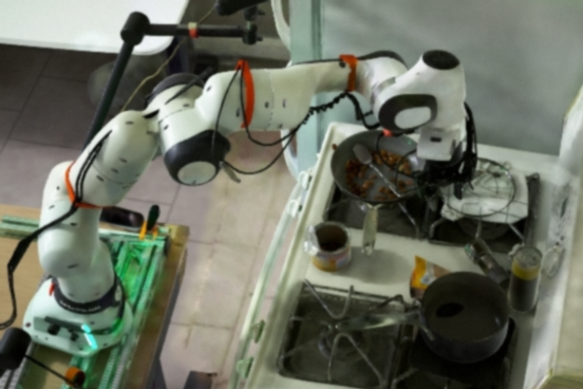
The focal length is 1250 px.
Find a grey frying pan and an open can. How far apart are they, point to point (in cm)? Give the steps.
Grey frying pan: pixel (370, 222), depth ≈ 250.1 cm
Open can: pixel (328, 230), depth ≈ 257.8 cm
Difference across the image ≈ 8.5 cm
Depth difference = 257.8 - 250.1 = 7.7 cm
Total distance = √(difference across the image² + depth difference²) = √(8.5² + 7.7²) = 11.5 cm
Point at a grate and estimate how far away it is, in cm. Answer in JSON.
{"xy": [370, 363], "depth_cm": 236.5}
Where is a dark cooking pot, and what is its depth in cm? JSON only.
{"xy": [486, 310], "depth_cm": 241.7}
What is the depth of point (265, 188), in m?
3.927
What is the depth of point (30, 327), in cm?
263.3
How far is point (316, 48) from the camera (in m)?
2.727
